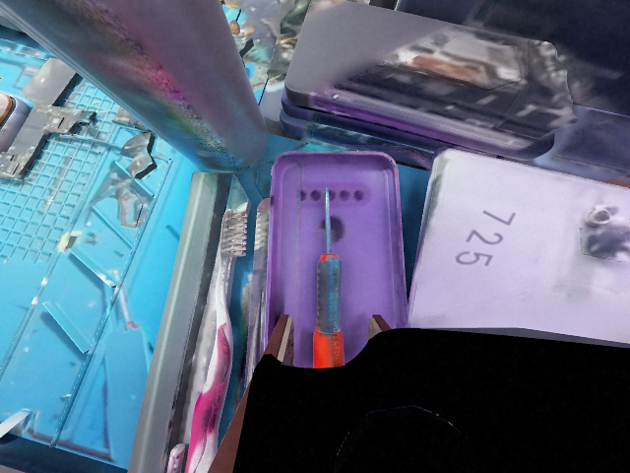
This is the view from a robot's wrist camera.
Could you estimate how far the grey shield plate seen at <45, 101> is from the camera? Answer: 127 mm
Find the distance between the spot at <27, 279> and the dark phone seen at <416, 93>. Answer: 254 mm
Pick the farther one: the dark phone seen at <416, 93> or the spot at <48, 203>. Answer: The spot at <48, 203>
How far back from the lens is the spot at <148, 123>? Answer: 76 mm
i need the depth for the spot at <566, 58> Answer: 114 mm
